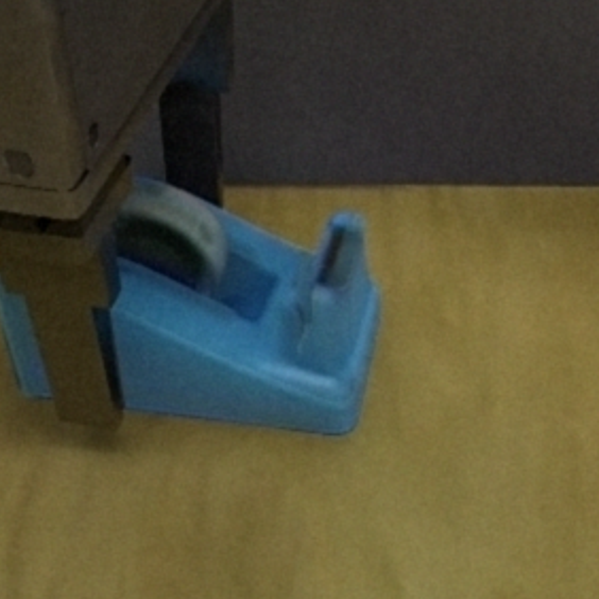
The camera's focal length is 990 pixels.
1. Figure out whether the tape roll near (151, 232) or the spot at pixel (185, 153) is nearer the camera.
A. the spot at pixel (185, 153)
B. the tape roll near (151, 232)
B
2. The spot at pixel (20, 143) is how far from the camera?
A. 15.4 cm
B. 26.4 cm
A
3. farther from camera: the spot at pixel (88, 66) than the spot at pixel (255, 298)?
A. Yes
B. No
B
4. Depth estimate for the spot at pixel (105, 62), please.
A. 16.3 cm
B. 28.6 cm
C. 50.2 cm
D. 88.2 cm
A
